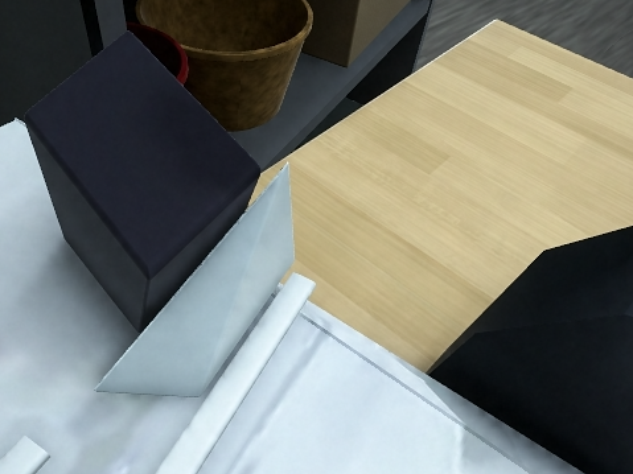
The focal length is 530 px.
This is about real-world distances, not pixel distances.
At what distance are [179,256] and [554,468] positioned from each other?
0.13 meters

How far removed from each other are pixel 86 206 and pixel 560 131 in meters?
0.33

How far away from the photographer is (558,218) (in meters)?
0.31

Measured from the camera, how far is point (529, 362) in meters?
0.17

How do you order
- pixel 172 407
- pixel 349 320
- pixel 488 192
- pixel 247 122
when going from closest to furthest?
pixel 172 407, pixel 349 320, pixel 488 192, pixel 247 122

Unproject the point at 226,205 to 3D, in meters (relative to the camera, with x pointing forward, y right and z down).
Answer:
(0.117, -0.020, -0.007)

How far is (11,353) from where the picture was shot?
0.478ft

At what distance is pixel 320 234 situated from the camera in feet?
0.92

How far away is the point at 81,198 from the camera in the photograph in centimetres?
12.5

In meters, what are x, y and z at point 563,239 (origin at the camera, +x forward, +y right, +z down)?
(0.301, 0.134, 0.002)

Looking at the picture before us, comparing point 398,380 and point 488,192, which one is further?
point 488,192

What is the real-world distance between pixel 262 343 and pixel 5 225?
99mm

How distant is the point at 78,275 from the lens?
166 millimetres

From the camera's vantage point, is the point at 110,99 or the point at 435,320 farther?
the point at 435,320

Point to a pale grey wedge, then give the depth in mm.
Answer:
(220,292), 131 mm

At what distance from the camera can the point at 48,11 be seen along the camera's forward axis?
0.32m

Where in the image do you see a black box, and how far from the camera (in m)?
[142, 189], 0.119 m

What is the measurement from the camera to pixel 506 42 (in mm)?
443

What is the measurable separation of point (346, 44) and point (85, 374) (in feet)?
2.78
